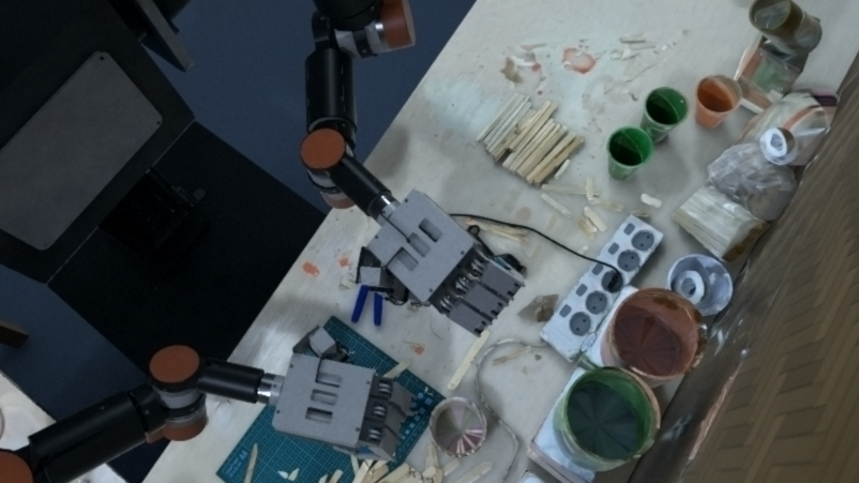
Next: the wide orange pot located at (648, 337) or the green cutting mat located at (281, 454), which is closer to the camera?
The wide orange pot, I think.
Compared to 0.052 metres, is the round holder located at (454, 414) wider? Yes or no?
yes
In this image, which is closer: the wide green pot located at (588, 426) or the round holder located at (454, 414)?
The wide green pot is the nearer one.
